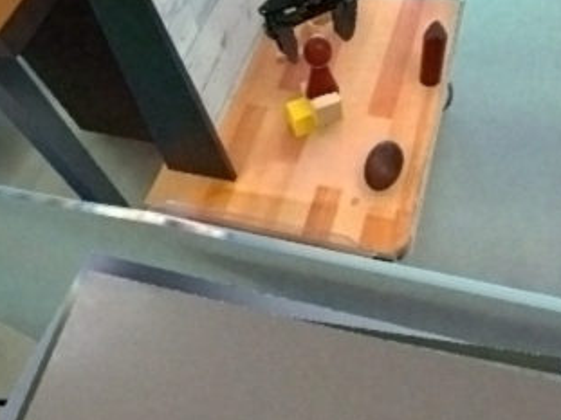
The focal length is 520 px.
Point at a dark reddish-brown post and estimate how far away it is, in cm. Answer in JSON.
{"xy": [439, 33], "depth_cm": 55.9}
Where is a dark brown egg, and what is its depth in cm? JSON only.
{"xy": [376, 170], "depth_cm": 52.3}
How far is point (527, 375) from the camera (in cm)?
27.1
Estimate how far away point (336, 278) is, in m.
0.361
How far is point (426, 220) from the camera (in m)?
1.136
